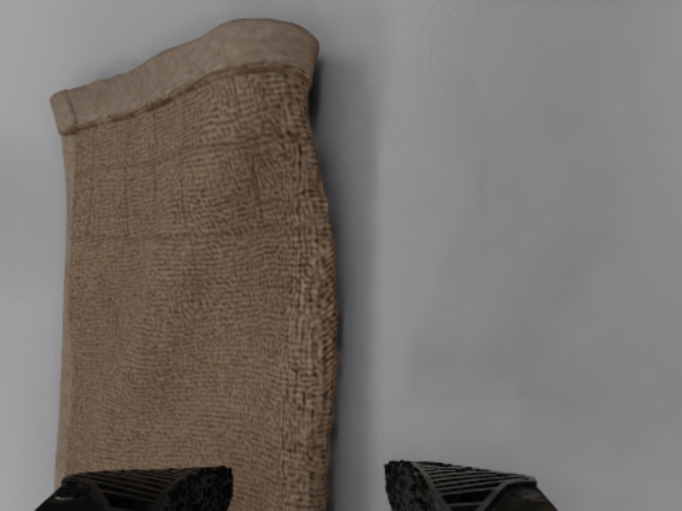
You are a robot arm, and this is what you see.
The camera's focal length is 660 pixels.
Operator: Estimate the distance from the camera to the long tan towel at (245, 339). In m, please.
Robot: 0.246 m
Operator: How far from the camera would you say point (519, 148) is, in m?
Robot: 0.196 m
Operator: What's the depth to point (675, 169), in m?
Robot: 0.171 m
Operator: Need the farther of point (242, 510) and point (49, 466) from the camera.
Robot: point (49, 466)
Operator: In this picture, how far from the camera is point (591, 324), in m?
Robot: 0.184 m
